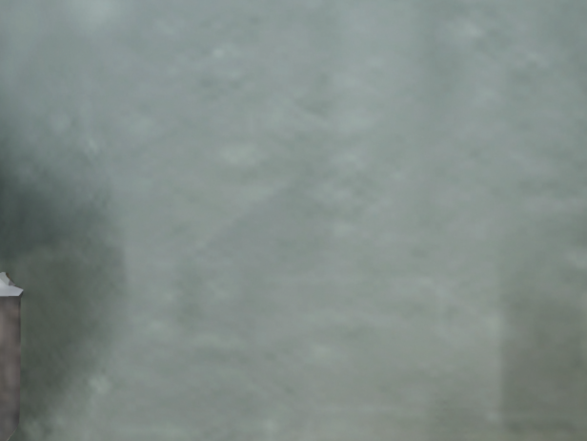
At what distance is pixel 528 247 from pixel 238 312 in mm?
50

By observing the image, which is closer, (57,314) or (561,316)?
(561,316)

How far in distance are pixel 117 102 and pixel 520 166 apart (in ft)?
0.224

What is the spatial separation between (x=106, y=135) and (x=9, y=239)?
27 millimetres

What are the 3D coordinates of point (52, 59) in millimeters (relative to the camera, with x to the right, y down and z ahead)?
(-41, -27, 168)

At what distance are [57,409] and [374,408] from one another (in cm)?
5.8

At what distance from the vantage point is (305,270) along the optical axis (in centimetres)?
16.2

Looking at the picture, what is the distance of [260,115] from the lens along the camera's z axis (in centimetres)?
16.0

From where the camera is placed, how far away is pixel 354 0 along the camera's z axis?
0.501 ft

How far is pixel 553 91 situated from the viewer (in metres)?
0.147

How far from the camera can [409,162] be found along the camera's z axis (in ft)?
0.506

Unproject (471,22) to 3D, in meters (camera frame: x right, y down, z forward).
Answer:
(0.028, -0.031, 0.148)

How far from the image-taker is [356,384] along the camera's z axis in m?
0.162

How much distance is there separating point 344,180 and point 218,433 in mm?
50

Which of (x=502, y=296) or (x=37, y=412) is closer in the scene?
(x=502, y=296)

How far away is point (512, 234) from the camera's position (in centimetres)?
15.2

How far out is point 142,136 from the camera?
166mm

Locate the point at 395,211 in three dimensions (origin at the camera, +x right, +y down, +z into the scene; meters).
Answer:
(0.017, -0.001, 0.156)

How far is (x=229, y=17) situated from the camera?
0.521ft

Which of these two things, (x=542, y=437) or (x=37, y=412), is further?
(x=37, y=412)
